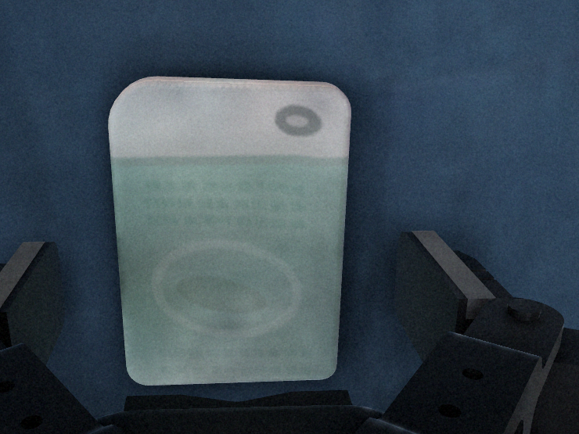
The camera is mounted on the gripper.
Seen from the camera, of the spot at pixel 308,171 and the spot at pixel 185,399 the further one is the spot at pixel 308,171.
Measured from the camera, the spot at pixel 156,289 is 0.155 m away.
In this image, the depth of the spot at pixel 489,396 is roughly 0.078 m.
